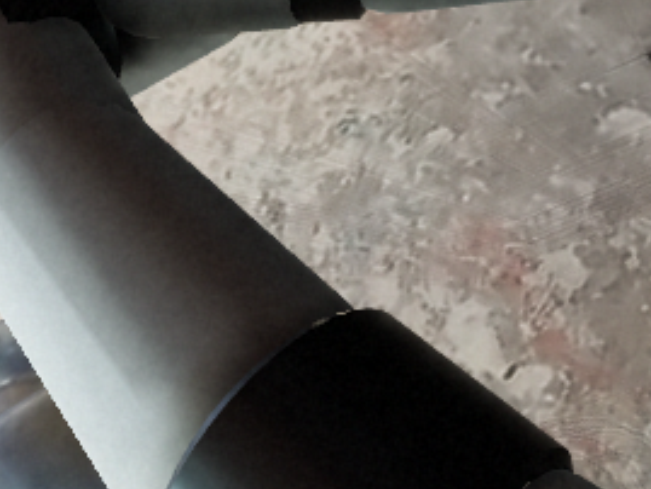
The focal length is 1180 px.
**Looking at this photo, what's the depth of pixel (243, 446)? (Unit: centimetres) No need to be exact. Answer in a sentence.**
The distance between the lens and pixel (243, 446) is 26 cm.

**Looking at this photo, what's the depth of pixel (127, 340)? (Unit: centimetres) No need to be exact. Answer in a sentence.**
The distance between the lens and pixel (127, 340) is 29 cm.

**Looking at this photo, what's the depth of pixel (477, 482)? (Unit: centimetres) No need to be exact. Answer in a sentence.**
The distance between the lens and pixel (477, 482) is 25 cm.

